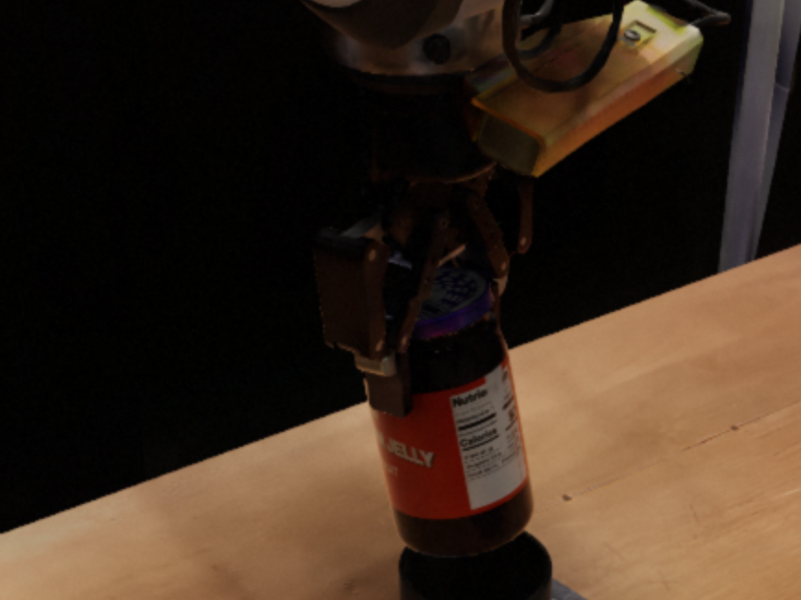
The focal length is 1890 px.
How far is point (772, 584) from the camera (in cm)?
107.5
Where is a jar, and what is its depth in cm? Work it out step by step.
Pixel: (460, 445)
Opposite edges: (378, 453), (522, 424)
Apparent size = √((522 - 378)² + (453 - 424)²) = 147 px
Real size ≈ 7.2 cm
Distance from the camera = focal length × real size / apparent size = 1890 × 7.2 / 147 = 92.6 cm
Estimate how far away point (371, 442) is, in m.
1.17
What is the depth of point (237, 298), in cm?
147.0
